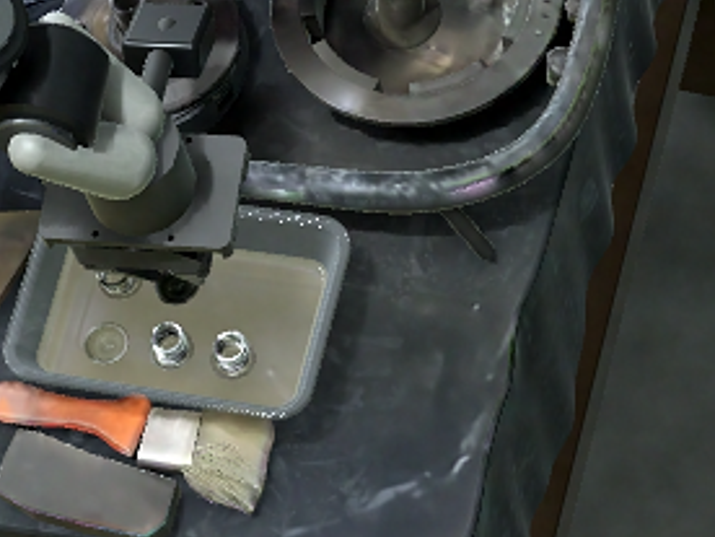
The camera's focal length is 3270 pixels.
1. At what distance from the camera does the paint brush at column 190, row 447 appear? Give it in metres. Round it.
1.8 m
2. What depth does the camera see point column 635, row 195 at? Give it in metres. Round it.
2.4 m
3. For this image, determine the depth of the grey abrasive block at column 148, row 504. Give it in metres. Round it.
1.7 m
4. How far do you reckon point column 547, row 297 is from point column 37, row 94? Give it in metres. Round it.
0.4 m
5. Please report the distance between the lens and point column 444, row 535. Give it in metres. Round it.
1.7 m
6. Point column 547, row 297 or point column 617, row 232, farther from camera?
point column 617, row 232
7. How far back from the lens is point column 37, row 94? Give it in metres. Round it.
1.6 m
